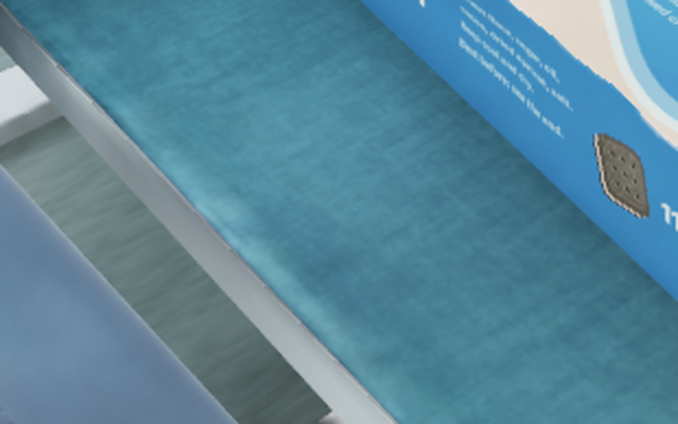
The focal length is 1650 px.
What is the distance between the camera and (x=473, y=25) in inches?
18.26

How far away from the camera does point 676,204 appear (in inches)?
15.90

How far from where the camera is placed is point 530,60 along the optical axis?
44.2cm

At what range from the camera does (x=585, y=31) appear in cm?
42.6

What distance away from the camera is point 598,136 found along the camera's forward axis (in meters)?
0.43

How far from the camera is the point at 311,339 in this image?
432 millimetres

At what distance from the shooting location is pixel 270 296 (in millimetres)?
444

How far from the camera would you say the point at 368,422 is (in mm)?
424
